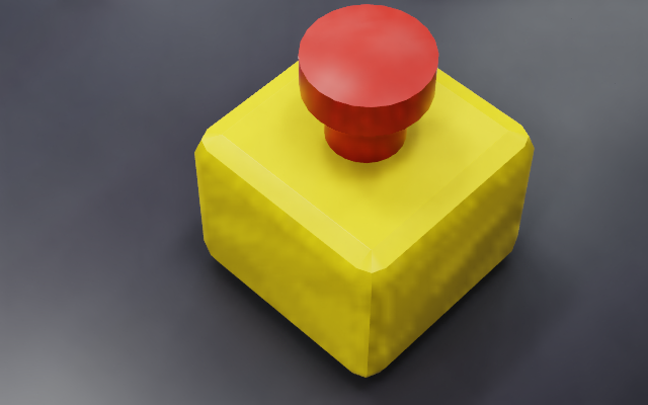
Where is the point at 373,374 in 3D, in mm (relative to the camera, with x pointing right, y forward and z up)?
(15, 426, -51)

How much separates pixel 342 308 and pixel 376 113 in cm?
5.9

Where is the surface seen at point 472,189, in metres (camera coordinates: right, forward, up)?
(0.042, 0.401, 0.004)

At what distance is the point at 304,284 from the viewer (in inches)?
16.12

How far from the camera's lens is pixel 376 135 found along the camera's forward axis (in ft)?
1.257

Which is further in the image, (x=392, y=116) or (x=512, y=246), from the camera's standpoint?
(x=512, y=246)

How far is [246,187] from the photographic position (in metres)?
0.403

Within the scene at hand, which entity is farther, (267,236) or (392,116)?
(267,236)

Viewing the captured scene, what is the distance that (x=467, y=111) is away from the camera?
1.362 ft

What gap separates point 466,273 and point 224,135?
0.085 m

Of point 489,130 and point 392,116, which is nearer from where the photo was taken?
point 392,116

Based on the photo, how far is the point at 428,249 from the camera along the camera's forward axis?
15.53 inches

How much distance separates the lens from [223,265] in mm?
451

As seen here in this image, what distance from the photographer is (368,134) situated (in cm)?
38.3

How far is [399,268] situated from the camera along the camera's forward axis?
0.388m
